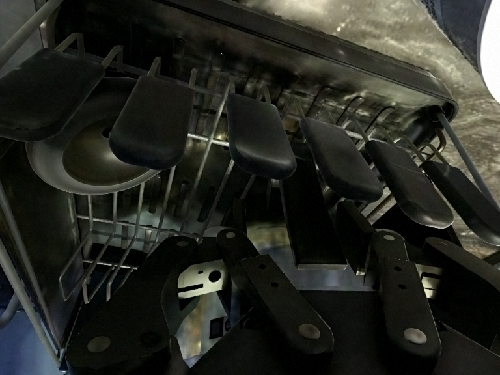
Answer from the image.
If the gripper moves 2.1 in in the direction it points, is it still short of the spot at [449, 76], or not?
Yes.
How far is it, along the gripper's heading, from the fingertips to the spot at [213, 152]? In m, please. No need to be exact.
0.15 m.
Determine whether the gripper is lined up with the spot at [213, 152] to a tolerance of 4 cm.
No.
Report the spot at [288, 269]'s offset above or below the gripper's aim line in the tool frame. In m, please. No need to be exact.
Down by 0.04 m.
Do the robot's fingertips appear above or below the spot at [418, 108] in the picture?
Below.
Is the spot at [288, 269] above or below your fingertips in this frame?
Below.
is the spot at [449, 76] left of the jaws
No.
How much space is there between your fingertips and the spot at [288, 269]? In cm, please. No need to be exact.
4 cm.
